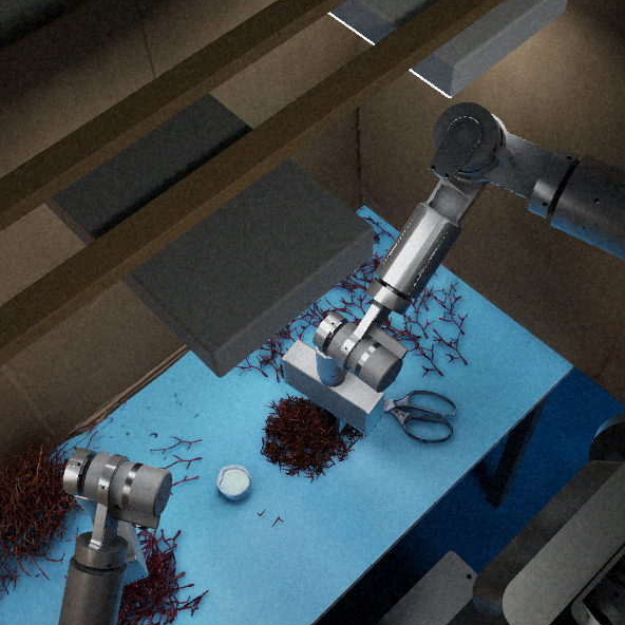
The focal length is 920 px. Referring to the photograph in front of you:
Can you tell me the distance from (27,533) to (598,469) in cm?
108.7

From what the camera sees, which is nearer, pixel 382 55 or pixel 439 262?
pixel 382 55

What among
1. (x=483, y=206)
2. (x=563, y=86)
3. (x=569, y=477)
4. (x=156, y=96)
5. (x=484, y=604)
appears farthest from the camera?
(x=569, y=477)

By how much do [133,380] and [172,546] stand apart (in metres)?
0.309

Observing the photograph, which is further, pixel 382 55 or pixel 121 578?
pixel 121 578

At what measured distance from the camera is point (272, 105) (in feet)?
4.736

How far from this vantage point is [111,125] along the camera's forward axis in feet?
3.032

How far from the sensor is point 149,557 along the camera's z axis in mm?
1472

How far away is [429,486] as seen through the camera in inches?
60.28

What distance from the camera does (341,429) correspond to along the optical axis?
60.94 inches

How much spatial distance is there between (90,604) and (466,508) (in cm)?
134.2

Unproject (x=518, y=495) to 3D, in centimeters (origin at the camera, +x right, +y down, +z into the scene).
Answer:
(51.3, 45.5, 228.3)

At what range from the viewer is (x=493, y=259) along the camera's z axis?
1.603 metres

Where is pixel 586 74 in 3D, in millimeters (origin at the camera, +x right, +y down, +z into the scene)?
(349, -303, 1166)

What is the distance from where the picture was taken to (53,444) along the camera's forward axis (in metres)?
1.579

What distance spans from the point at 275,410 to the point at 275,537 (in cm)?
22.5

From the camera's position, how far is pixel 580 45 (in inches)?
45.04
